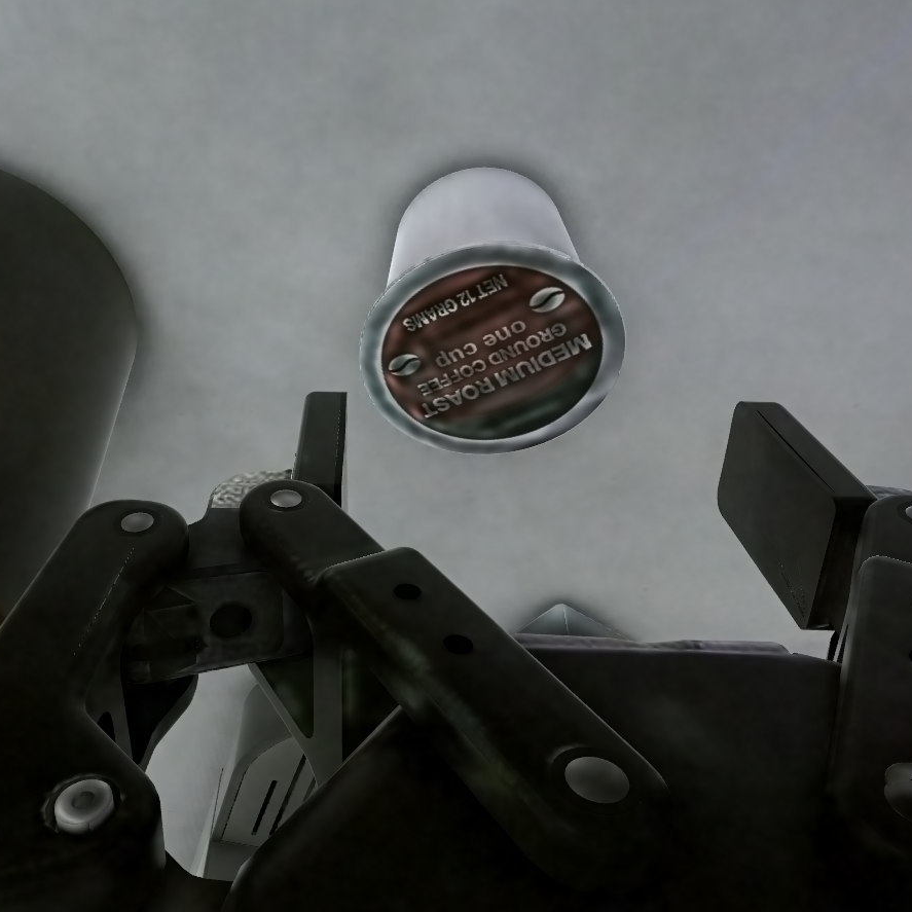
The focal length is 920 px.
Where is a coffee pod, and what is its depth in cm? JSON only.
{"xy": [461, 295], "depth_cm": 16.6}
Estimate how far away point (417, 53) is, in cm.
18.4
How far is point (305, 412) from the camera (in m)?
0.151
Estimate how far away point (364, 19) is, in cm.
18.0
